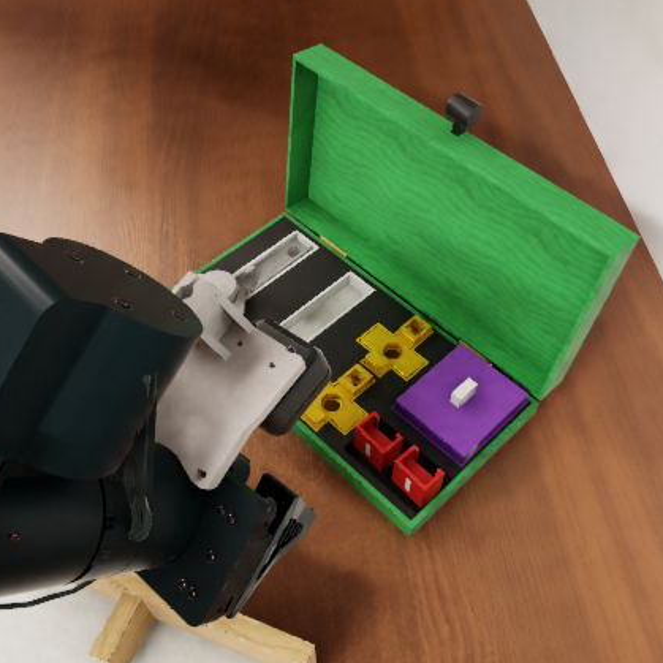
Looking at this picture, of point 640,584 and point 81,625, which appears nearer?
point 81,625

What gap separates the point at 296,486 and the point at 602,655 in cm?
22.0

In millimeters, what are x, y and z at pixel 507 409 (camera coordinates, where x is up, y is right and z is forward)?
(-54, 121, 502)

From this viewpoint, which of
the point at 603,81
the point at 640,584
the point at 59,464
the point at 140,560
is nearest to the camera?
the point at 59,464

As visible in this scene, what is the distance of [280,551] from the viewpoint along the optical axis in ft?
1.22

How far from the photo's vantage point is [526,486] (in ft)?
1.63

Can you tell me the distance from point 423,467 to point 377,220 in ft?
0.68

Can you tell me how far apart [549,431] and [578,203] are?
167mm

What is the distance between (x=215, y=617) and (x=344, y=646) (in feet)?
0.49

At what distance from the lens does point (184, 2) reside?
0.86 metres

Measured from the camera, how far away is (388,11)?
85.1 centimetres

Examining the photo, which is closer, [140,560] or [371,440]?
[140,560]

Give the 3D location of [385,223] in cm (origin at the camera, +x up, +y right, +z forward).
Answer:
(8.4, 4.3, 58.8)

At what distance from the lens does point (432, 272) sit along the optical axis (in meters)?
0.57

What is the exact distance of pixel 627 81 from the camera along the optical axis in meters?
0.65

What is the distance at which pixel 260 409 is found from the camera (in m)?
0.30

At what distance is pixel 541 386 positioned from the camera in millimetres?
523
